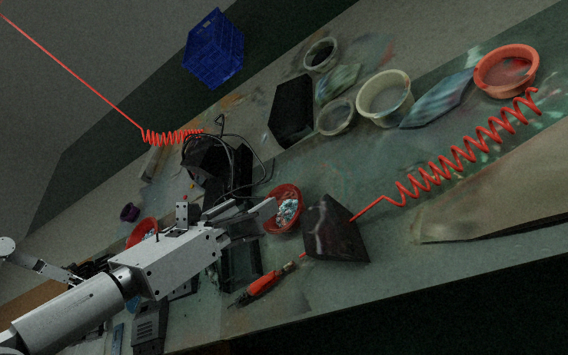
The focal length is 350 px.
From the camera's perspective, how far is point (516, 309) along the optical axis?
1282mm

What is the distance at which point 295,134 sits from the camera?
1.279 meters

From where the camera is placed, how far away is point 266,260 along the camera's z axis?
1.132 meters

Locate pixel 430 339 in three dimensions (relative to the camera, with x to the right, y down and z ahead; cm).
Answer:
(59.3, 65.7, 141.4)

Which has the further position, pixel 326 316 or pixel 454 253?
pixel 326 316

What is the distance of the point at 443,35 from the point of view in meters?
1.099

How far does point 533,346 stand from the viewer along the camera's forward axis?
1.204m

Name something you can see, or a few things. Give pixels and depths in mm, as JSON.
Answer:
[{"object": "cream tub", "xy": [390, 102], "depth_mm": 1047}, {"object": "dark grey casing", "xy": [161, 314], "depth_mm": 1293}, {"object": "beige flat slab", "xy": [529, 184], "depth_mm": 699}, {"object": "orange-red round container", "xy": [493, 75], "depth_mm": 895}]

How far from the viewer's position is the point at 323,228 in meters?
0.925

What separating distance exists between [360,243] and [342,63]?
2.488ft

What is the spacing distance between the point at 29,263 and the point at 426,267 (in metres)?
1.254

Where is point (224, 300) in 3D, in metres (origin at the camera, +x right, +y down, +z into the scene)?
(-0.199, 0.411, 1.169)

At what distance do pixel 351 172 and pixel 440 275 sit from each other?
1.331 feet

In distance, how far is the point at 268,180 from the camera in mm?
1279

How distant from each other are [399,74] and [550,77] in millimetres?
359

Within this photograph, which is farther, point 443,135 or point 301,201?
point 301,201

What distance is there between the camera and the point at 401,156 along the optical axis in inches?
38.99

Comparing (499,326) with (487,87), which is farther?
(499,326)
